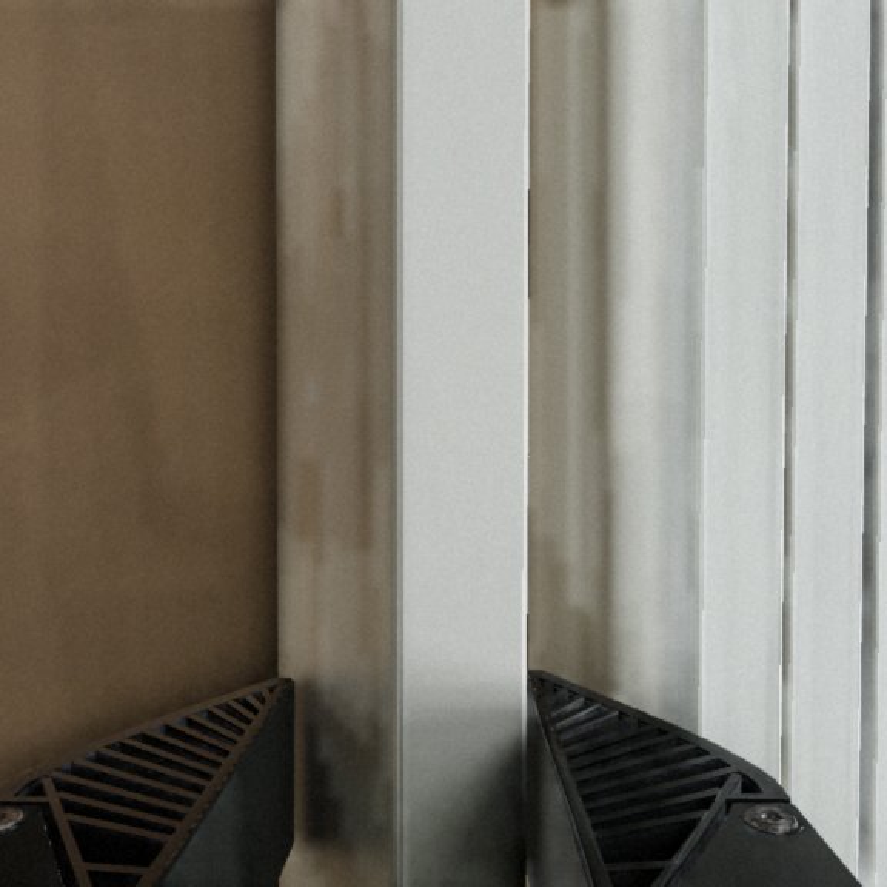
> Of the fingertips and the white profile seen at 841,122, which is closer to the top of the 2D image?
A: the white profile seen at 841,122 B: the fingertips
A
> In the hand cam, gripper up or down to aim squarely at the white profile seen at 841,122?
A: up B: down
A
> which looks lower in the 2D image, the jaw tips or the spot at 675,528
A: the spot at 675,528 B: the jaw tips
B
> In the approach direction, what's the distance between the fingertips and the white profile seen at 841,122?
0.4 inches
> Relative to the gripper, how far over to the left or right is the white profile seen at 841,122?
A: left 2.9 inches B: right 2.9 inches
B
